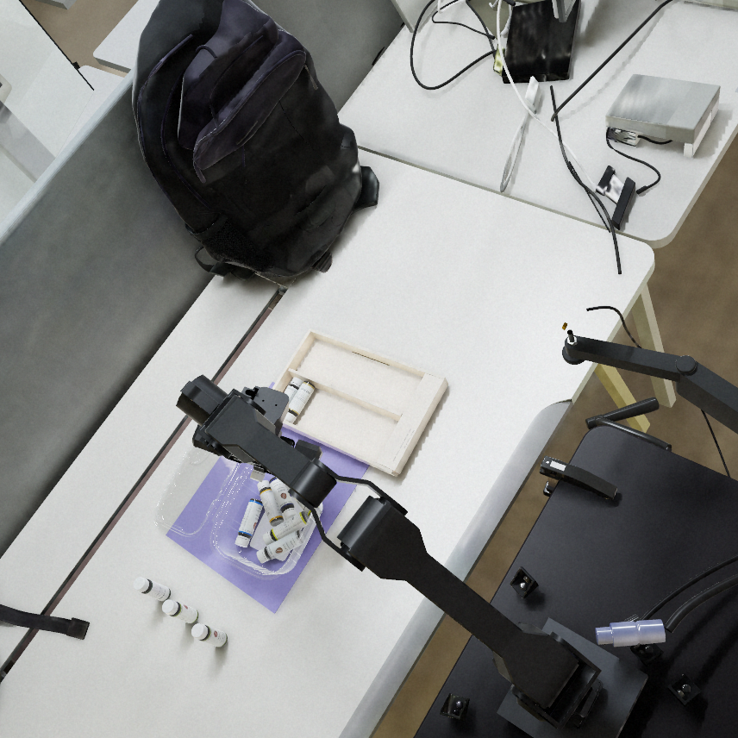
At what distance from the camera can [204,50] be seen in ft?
4.244

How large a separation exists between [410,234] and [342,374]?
0.307 metres

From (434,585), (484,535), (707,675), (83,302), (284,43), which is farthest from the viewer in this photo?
(83,302)

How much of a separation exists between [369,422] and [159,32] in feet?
2.294

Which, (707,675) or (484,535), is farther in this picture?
(484,535)

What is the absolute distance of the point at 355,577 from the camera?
4.180 ft

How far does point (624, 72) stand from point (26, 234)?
110.9 centimetres

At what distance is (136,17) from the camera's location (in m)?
2.177

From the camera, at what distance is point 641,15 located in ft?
5.287

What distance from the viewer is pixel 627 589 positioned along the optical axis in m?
1.113

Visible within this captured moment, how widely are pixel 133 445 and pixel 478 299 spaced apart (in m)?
0.686

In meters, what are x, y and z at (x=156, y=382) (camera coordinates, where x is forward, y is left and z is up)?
(1.586, 0.405, -0.026)

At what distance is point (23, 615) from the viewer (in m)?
1.439

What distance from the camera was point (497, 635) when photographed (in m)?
0.923

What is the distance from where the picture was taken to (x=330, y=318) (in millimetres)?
1520

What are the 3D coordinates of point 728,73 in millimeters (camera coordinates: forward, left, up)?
(1480, -647, 532)

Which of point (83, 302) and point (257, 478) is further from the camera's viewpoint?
point (83, 302)
